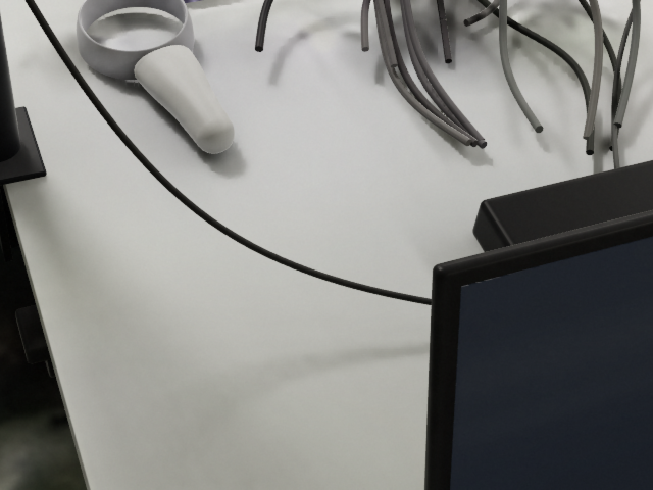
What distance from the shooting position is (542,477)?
523mm

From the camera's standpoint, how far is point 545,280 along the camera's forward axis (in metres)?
0.457

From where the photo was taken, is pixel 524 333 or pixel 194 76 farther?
pixel 194 76

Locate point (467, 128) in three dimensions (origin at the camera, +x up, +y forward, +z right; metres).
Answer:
(0.086, 0.824, 0.104)

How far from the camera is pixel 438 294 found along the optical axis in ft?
1.448

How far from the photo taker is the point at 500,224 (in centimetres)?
73.6

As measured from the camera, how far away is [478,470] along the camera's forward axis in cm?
50.2

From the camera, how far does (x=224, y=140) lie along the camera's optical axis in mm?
782

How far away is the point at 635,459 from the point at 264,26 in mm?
458

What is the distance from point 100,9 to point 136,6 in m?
0.030

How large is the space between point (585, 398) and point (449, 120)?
0.366m

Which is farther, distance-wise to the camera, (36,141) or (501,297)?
(36,141)

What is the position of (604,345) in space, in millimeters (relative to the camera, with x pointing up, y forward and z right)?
(-44, 492, 122)

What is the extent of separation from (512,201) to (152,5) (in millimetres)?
338

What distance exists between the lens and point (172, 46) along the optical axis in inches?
32.55

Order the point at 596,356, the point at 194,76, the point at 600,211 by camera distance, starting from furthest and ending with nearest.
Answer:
1. the point at 194,76
2. the point at 600,211
3. the point at 596,356

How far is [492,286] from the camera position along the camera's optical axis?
0.448 metres
